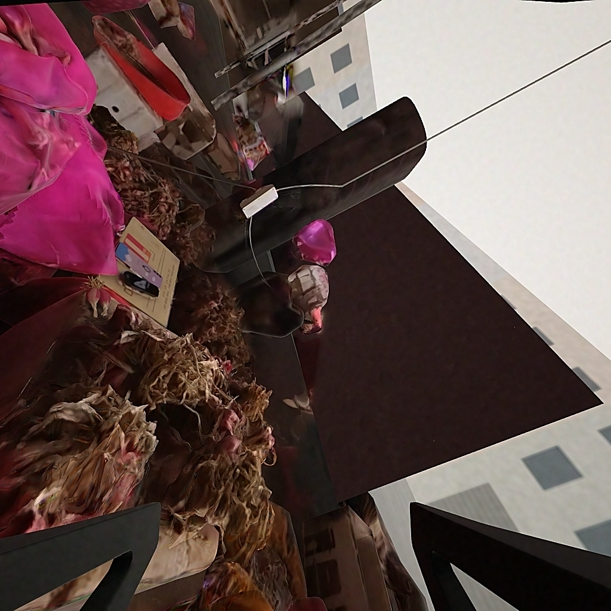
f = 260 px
How far does the camera sit from the surface at x=54, y=123? Reply in plain English.
Answer: Close to 39.1 centimeters.
Depth of the white rectangular box seen at x=262, y=196 from the viewer? Reply in plain English.
Answer: Depth: 118.0 centimeters.
depth from camera for the surface at x=117, y=356
Reply in plain English.
Answer: Looks like 38.4 centimeters.
Measure the surface at x=54, y=123 to the white rectangular box seen at x=262, y=196, straight line. Reply in plain English.
Answer: About 84.1 centimeters, straight-line.
